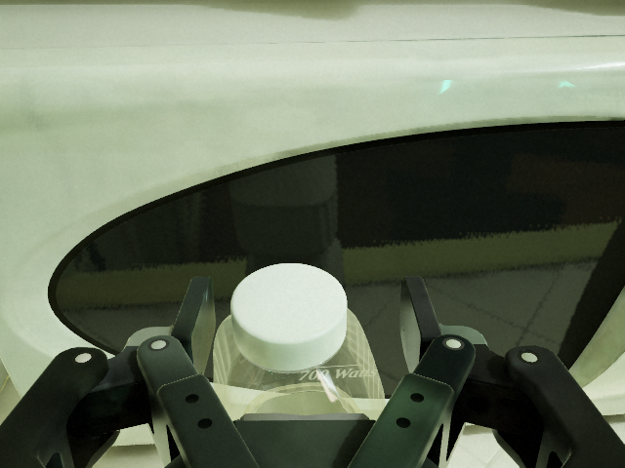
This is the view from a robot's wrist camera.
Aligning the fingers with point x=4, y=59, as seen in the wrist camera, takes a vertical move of 7.2 centimetres up.
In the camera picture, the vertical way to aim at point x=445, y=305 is down.
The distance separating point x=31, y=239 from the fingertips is 14.1 centimetres.
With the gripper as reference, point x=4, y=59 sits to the left.
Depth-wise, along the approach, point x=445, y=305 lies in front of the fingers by 8.9 centimetres.
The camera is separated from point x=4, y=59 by 23.4 centimetres.
